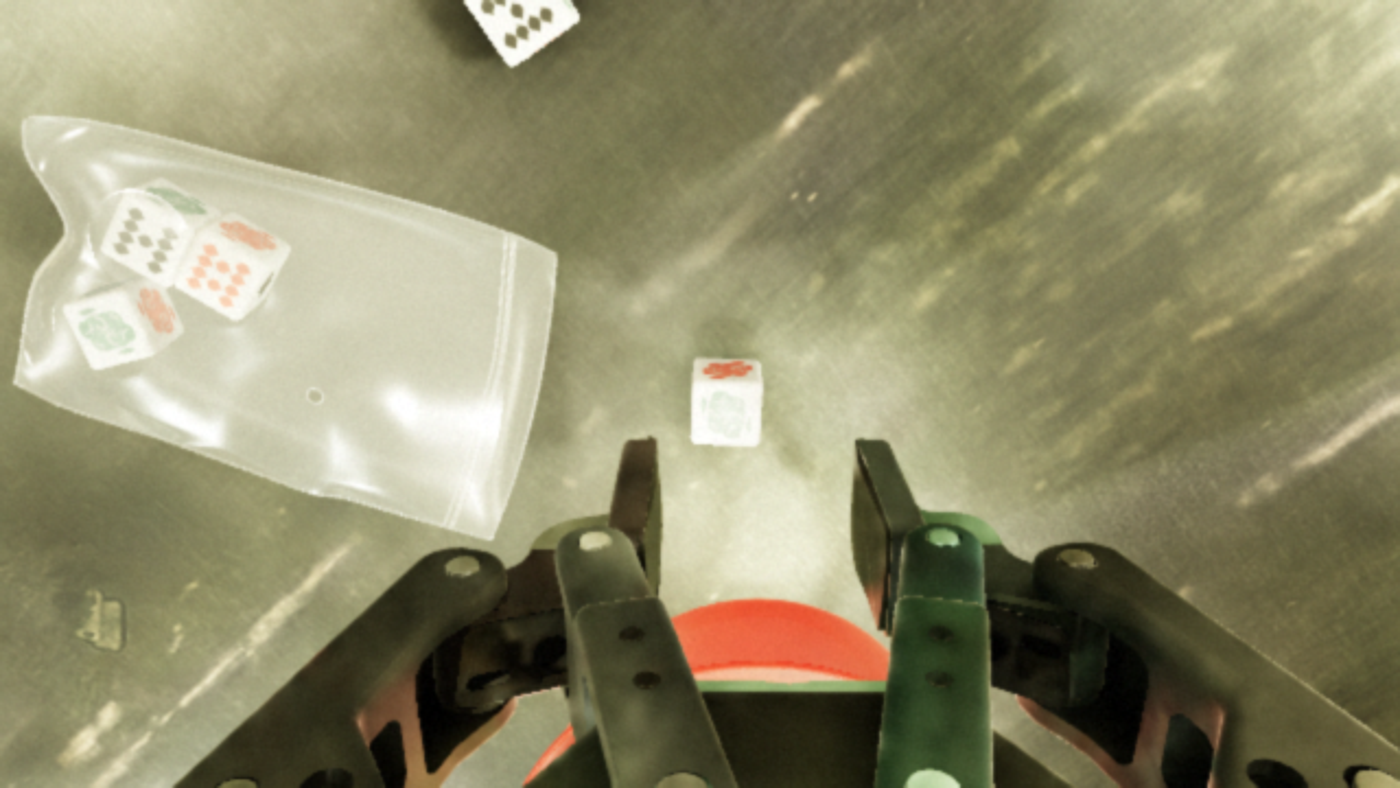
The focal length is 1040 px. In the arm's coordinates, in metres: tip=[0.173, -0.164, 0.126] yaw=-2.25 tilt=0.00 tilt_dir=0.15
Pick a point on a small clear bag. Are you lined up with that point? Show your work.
Small clear bag: pixel (386, 362)
Going straight down, the gripper lands at: (747, 409)
Offset right in the picture ≈ -0.081 m
Offset up in the picture ≈ 0.010 m
Picture right, in the arm's axes = (cos(yaw), sin(yaw)) = (cos(-2.25), sin(-2.25)) = (-0.628, -0.778)
Picture up, in the arm's axes = (-sin(yaw), cos(yaw)) = (0.778, -0.628)
Move = offset right · picture right + offset up · picture up = -0.081 · (-0.628, -0.778) + 0.010 · (0.778, -0.628) = (0.059, 0.057) m
Goal = tip + move = (0.173, -0.164) + (0.059, 0.057) = (0.232, -0.107) m
Length of the move = √(0.059² + 0.057²) = 0.082 m
Lined up (within 0.02 m)? 0.082 ≥ 0.02, so no
